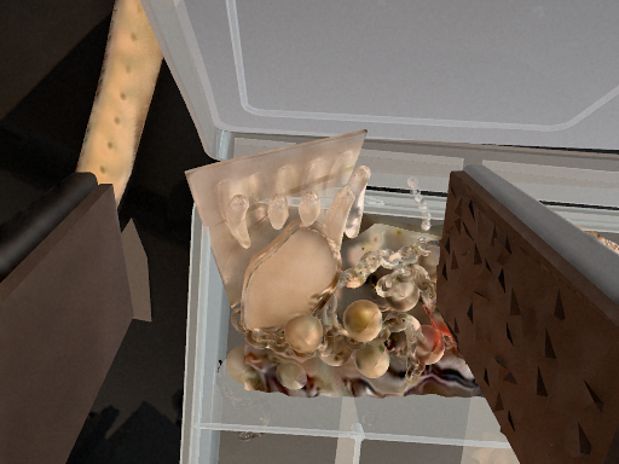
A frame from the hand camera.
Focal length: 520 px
Find the difference in distance from the camera, the point at 149,175 versus the beige accessory at 253,237. Answer in meters.

About 0.033 m

In three-dimensional space, how far apart are the beige accessory at 253,237 and the point at 586,279, in meters?

About 0.088 m

How far from the camera would you say the point at 498,190 is, in meters?

About 0.073 m

Need depth of the point at 457,359 from the camera. Answer in meters.

About 0.152 m

Estimate how far from the lens the point at 96,308 is. Answer in meters.

About 0.072 m

Compared to the point at 586,279, how much farther from the lens is the point at 312,296, in meters?

About 0.081 m

From where this photo was taken, how far away is the point at 432,233, in meters?

About 0.151 m

From the point at 96,308, how far is the point at 498,190, in meters?

About 0.058 m

